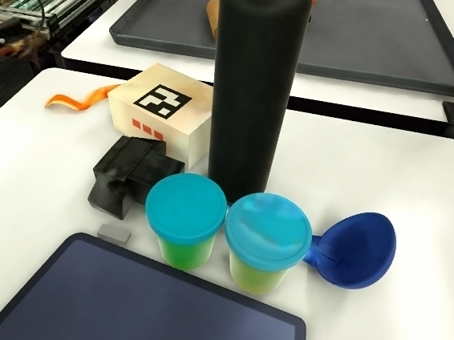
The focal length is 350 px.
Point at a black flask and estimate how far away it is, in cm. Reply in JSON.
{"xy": [266, 2], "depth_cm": 24.2}
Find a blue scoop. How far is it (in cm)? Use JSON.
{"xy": [350, 257], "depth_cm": 34.6}
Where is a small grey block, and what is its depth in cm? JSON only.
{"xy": [124, 239], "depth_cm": 36.0}
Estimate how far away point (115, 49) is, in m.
0.631
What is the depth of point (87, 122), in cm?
50.1
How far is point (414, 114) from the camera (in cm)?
51.6
